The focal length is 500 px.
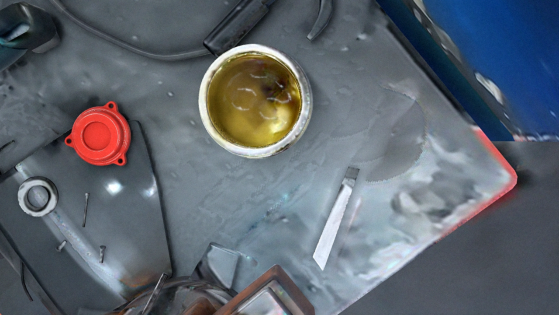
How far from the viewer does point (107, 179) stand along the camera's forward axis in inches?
20.99

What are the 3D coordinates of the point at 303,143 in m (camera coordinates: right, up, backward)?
(0.025, 0.015, -0.534)

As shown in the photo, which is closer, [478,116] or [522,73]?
[522,73]

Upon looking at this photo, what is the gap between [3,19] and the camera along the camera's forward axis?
0.477 metres

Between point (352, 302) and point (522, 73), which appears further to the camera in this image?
point (352, 302)

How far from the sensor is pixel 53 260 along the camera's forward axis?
0.538m

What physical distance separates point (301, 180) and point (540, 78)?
0.803 ft

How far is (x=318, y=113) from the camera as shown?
1.747ft

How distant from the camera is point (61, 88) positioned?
0.542m

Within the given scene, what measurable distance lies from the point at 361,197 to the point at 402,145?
71 mm

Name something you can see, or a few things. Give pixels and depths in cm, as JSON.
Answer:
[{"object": "metal washer ring", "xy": [31, 208], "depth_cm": 53.4}, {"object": "grey cable", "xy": [159, 56], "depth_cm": 52.3}, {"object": "white strip", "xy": [319, 252], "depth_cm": 53.5}, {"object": "open metal tin", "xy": [238, 103], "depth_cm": 50.4}, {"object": "red round cap", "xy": [101, 129], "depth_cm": 51.5}]

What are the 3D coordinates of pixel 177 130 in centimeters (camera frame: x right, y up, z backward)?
(-10.9, 2.9, -53.9)

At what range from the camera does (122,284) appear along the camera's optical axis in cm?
53.7

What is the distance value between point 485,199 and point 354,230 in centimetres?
14.2

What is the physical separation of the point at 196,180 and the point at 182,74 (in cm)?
11.4

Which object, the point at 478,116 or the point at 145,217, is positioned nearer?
the point at 145,217

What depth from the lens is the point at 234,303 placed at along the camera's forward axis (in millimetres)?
456

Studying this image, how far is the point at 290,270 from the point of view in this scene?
21.26 inches
